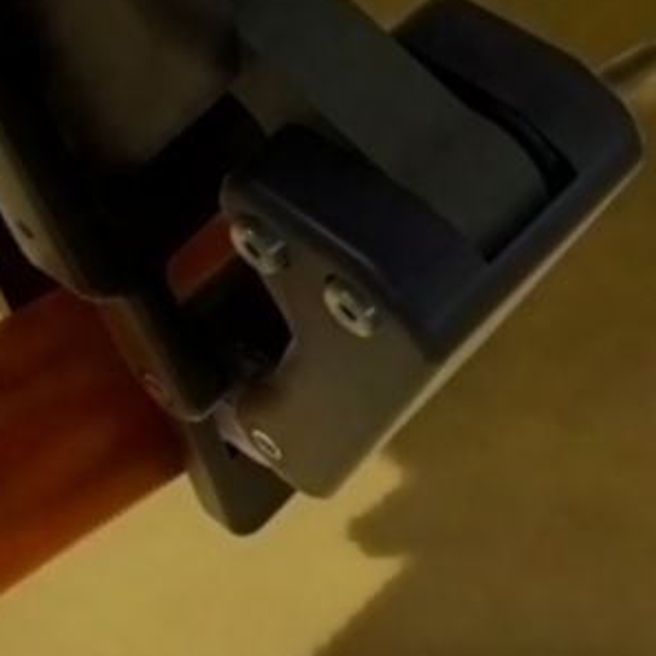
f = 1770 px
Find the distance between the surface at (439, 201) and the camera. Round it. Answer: 13 cm
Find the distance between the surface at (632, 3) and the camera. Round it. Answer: 42 cm
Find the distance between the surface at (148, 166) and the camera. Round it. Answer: 18 cm
